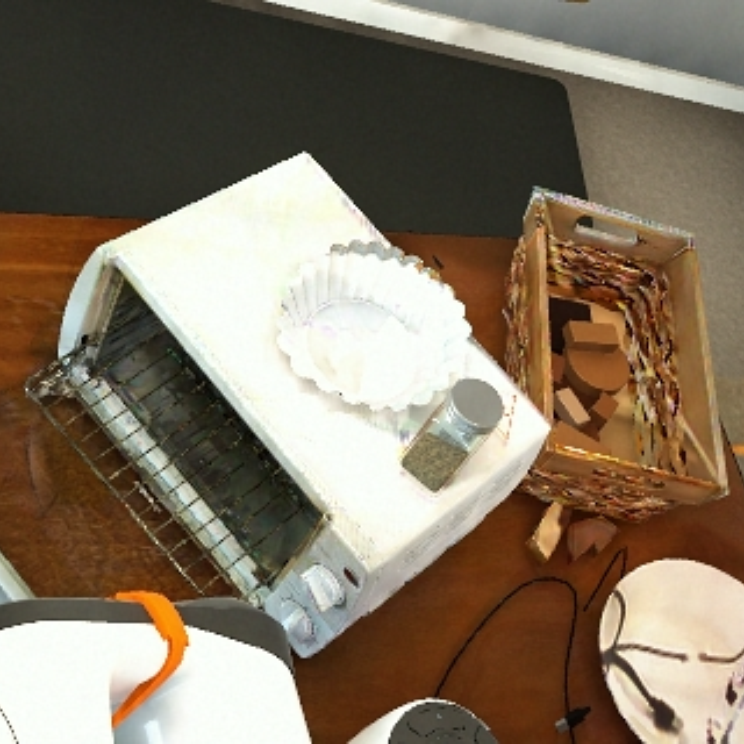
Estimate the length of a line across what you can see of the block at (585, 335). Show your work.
Physical size: about 6.0 cm
Edge pixels: (562, 334), (618, 338)
Apparent size = sqrt((618 - 562)^2 + (338 - 334)^2) = 56 px
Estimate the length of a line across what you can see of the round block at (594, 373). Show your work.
Physical size: about 5.1 cm
Edge pixels: (593, 397), (595, 351)
Apparent size = sqrt((595 - 593)^2 + (397 - 351)^2) = 46 px
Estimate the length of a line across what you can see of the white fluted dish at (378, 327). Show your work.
Physical size: about 15.4 cm
Edge pixels: (288, 282), (460, 368)
Apparent size = sqrt((460 - 288)^2 + (368 - 282)^2) = 192 px
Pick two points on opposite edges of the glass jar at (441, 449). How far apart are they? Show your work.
Physical size: about 4.3 cm
Edge pixels: (418, 431), (462, 467)
Apparent size = sqrt((462 - 418)^2 + (467 - 431)^2) = 57 px
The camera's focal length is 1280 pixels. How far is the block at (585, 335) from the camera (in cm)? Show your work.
Distance from the camera = focal length * physical size / apparent size = 1280 * 6.0 / 56 = 137.1 cm
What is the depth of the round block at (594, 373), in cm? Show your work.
Distance from the camera = focal length * physical size / apparent size = 1280 * 5.1 / 46 = 141.9 cm
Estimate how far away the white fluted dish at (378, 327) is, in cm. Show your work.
Distance from the camera = focal length * physical size / apparent size = 1280 * 15.4 / 192 = 102.7 cm
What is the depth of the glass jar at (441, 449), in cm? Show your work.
Distance from the camera = focal length * physical size / apparent size = 1280 * 4.3 / 57 = 96.6 cm
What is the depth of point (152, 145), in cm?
236.5
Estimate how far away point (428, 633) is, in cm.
116.9
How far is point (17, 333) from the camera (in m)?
1.185
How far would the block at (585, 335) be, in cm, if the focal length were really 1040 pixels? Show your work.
Distance from the camera = focal length * physical size / apparent size = 1040 * 6.0 / 56 = 111.4 cm
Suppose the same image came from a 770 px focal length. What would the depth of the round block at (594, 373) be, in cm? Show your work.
Distance from the camera = focal length * physical size / apparent size = 770 * 5.1 / 46 = 85.4 cm
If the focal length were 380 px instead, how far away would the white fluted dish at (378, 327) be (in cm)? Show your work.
Distance from the camera = focal length * physical size / apparent size = 380 * 15.4 / 192 = 30.5 cm
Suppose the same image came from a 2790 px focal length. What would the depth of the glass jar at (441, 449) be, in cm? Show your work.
Distance from the camera = focal length * physical size / apparent size = 2790 * 4.3 / 57 = 210.5 cm
